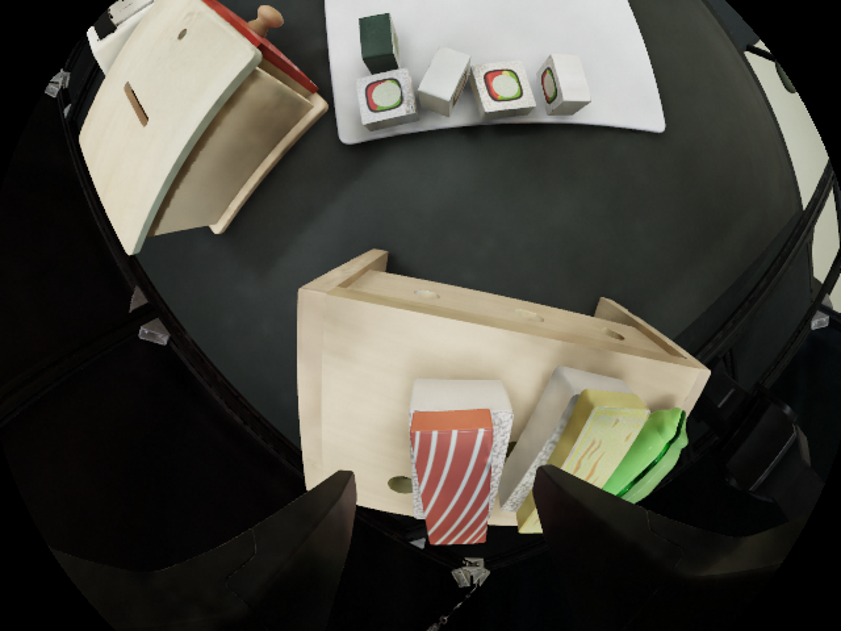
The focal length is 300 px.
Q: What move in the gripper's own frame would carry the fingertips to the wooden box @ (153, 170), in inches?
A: left by 6; up by 5; forward by 2
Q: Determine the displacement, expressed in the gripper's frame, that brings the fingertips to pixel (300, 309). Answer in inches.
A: left by 2; up by 2; forward by 2
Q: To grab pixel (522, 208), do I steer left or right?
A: right
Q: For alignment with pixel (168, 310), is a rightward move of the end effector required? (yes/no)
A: no
